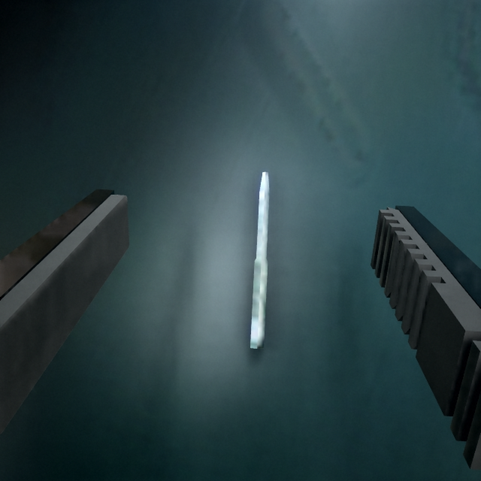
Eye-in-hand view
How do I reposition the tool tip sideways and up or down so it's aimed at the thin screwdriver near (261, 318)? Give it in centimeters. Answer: Right 0.2 cm / down 5.9 cm.
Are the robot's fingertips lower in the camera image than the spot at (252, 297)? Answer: No.
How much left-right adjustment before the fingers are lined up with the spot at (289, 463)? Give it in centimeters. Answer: Right 1.4 cm.
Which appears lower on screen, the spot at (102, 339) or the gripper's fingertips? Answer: The spot at (102, 339).
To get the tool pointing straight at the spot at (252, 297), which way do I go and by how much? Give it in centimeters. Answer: Left 0.1 cm / down 5.5 cm.
